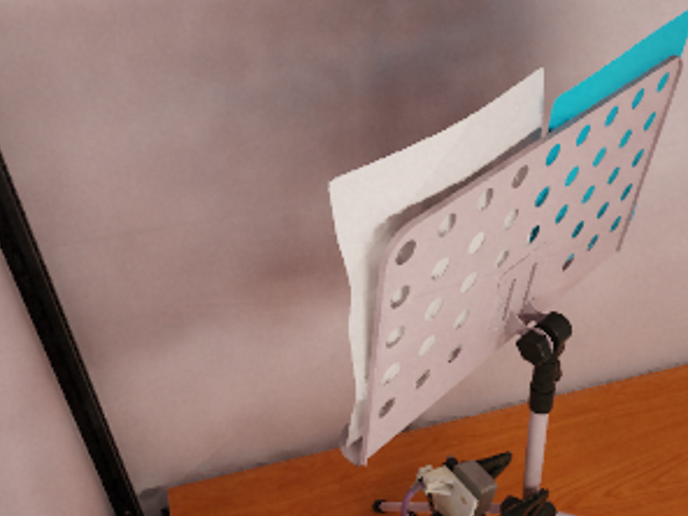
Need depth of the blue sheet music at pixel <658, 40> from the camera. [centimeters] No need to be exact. 75 cm from the camera.
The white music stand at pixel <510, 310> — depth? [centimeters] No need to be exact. 81 cm.
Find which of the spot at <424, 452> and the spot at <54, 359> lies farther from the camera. The spot at <424, 452> is farther.
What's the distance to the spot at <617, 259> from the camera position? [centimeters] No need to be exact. Roughly 128 cm from the viewpoint.
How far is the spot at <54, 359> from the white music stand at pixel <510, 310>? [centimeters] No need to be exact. ~60 cm
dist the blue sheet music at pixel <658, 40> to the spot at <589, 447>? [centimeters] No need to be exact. Straight line: 77 cm.
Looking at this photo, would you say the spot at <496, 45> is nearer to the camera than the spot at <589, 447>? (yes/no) yes
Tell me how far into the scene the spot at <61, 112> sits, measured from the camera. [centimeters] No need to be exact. About 97 cm.
